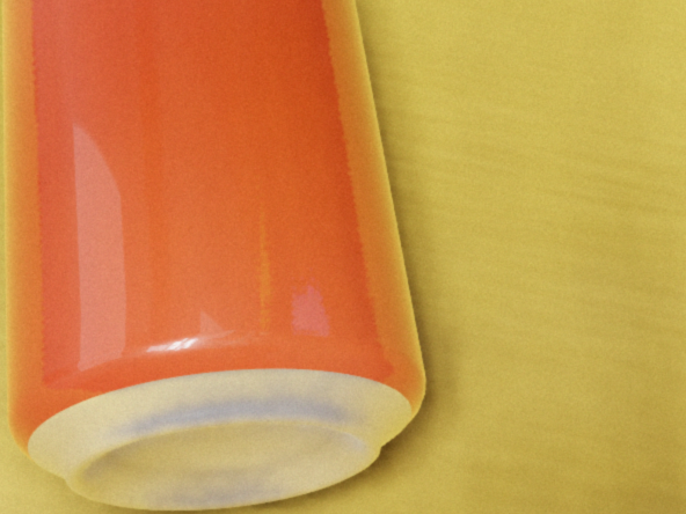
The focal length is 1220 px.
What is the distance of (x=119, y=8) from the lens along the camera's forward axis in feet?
0.61

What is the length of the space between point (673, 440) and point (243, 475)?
8.3 centimetres

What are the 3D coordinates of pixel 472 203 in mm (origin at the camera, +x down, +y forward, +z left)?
(-11, 252, -26)

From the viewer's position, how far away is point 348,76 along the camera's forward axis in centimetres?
19.8

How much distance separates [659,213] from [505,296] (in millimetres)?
39

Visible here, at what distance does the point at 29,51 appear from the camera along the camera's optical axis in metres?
0.19

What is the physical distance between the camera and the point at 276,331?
165 millimetres

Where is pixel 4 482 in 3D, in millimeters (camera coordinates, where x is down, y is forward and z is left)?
(40, 214, 60)

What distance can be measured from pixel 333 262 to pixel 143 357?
0.03 meters

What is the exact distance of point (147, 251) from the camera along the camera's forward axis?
0.553ft

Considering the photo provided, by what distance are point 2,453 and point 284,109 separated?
0.279 ft

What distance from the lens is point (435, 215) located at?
0.25m

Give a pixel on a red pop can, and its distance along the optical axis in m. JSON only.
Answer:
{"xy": [187, 311], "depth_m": 0.164}

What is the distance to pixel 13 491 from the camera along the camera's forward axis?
0.21m

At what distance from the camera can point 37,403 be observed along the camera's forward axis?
17.2cm
